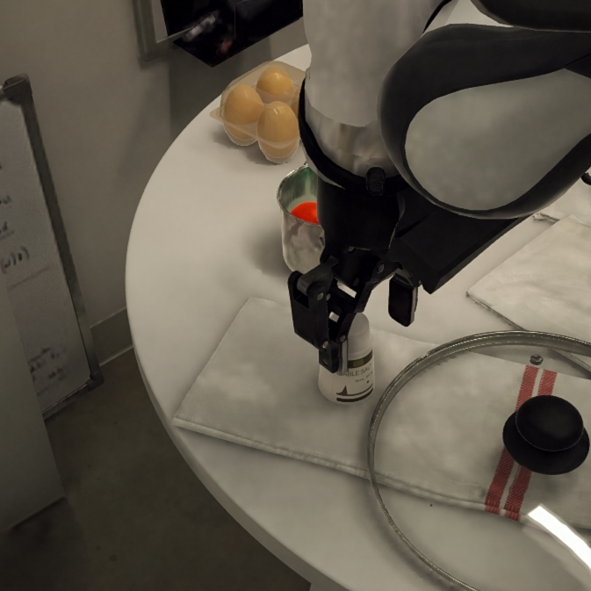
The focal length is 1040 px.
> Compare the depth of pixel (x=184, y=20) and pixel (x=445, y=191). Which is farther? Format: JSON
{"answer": "pixel (x=184, y=20)"}
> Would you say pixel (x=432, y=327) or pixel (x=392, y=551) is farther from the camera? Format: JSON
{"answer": "pixel (x=432, y=327)"}
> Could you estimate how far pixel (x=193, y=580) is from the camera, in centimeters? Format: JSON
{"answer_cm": 149.2}
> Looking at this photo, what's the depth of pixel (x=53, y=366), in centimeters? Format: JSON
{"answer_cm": 168.8}
